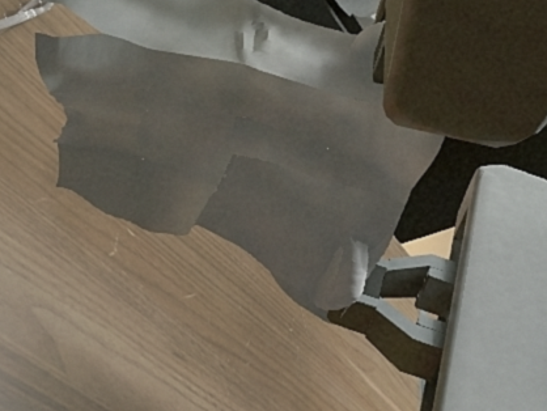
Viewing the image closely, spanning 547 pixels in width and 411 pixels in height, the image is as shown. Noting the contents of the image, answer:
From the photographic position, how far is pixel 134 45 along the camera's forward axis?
25.8 centimetres

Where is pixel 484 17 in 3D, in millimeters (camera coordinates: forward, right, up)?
(156, 44, 39)

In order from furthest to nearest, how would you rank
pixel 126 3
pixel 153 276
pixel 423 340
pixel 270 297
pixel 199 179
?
pixel 270 297, pixel 153 276, pixel 199 179, pixel 423 340, pixel 126 3

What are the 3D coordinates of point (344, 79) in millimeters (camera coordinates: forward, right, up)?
(270, 26, 45)

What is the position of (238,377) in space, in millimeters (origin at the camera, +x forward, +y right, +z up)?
(539, -25, -124)

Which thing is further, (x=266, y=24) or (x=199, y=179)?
(x=199, y=179)

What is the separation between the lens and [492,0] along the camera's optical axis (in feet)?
0.504

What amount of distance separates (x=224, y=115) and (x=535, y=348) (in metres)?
0.148

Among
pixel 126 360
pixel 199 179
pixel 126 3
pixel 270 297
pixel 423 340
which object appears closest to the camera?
pixel 126 3

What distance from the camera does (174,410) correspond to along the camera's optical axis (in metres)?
0.472

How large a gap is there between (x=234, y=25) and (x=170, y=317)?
26.9 centimetres

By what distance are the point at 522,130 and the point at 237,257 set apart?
42.7cm

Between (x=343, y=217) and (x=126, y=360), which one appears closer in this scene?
(x=343, y=217)

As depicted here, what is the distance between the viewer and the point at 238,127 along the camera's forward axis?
0.299m

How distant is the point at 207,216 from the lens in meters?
0.309

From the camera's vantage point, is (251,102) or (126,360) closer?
(251,102)

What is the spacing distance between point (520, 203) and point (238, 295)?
10.79 inches

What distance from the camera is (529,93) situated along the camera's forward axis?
0.167 metres

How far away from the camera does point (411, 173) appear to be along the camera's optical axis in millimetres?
280

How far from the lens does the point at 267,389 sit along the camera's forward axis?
1.852 ft

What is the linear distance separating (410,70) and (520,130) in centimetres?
3.1

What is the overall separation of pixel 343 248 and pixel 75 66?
0.122 m

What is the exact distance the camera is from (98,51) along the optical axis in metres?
0.257
